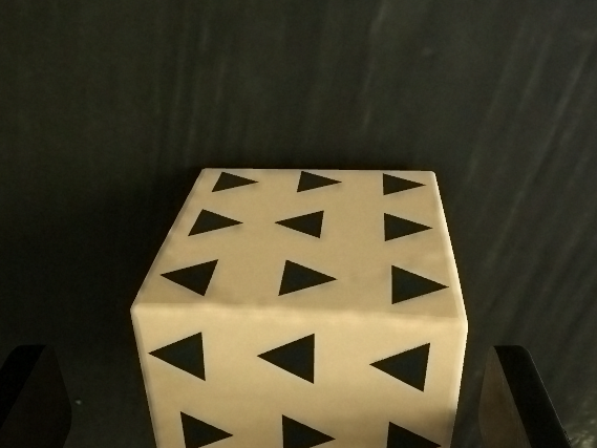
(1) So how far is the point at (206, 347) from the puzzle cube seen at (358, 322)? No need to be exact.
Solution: Best guess: 3 centimeters.
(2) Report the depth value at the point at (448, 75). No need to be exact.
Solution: About 14 centimeters from the camera.
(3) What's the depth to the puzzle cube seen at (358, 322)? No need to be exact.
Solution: It's about 10 centimeters away.
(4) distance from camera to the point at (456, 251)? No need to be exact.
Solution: The camera is 16 centimeters from the point at (456, 251).
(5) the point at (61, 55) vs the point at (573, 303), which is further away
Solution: I think the point at (573, 303).
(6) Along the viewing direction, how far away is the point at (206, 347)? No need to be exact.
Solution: Depth: 11 centimeters.
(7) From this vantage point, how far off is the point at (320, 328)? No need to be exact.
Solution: Depth: 10 centimeters.
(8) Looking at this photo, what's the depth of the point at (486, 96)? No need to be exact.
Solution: 14 centimeters from the camera.
